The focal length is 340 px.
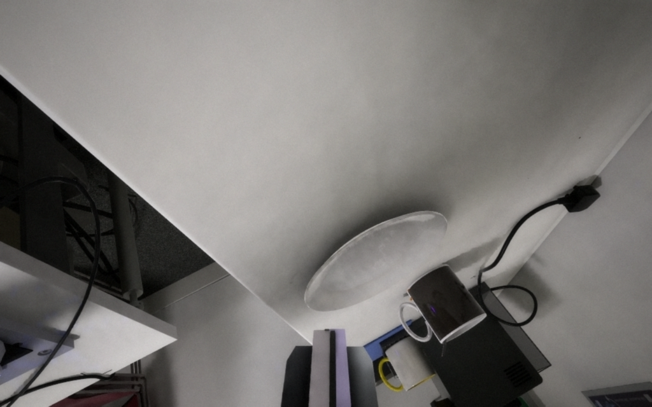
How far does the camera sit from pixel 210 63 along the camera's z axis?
159mm

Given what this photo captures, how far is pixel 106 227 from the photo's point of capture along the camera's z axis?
1.365 meters

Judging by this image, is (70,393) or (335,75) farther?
(70,393)

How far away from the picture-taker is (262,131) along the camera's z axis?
20.1cm

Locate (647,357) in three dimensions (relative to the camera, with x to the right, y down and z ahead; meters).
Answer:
(0.647, 0.309, 0.682)

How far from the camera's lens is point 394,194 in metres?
0.330

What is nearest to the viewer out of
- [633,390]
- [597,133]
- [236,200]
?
[236,200]

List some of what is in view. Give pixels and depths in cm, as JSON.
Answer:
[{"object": "white plate", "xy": [375, 245], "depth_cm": 38.9}]

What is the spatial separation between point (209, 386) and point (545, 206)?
1.567 metres

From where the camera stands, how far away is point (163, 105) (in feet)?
0.536

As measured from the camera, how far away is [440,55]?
220mm

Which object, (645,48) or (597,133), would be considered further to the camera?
(597,133)

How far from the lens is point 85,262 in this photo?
1.454 m

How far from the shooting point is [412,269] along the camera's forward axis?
1.534 feet

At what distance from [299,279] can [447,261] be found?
318mm

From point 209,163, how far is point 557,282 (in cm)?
92.7

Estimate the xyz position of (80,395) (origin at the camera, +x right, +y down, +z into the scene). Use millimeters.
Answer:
(-951, 746, 1314)

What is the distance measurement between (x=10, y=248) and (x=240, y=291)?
1451 mm
